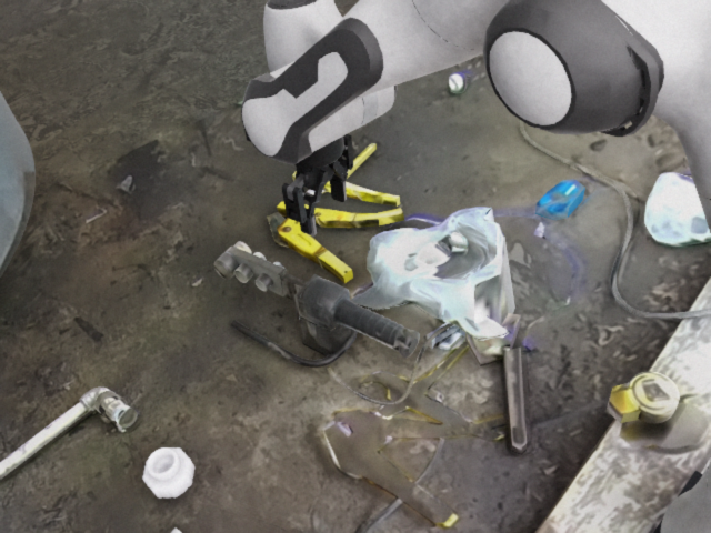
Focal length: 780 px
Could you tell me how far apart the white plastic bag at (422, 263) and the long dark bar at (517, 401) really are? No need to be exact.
28 cm
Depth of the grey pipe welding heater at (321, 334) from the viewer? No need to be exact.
115 cm
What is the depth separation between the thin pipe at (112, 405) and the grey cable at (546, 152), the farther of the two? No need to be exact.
29 cm
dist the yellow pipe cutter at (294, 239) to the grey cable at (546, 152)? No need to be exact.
49 cm
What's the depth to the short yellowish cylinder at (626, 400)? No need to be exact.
99 cm
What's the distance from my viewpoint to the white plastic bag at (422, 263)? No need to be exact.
125 cm
